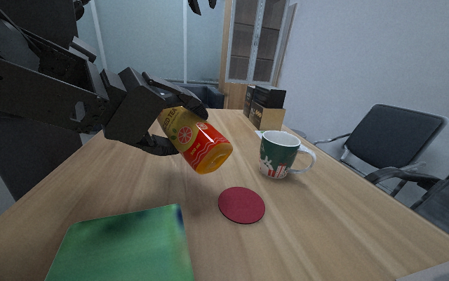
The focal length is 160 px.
which farther the red round coaster or the yellow red drink bottle: the red round coaster
further back: the visitor chair near (414, 130) or the office chair near (424, 178): the visitor chair
the red round coaster width, estimated: 9.1 centimeters
the green patterned mug breadth: 12.4 centimeters
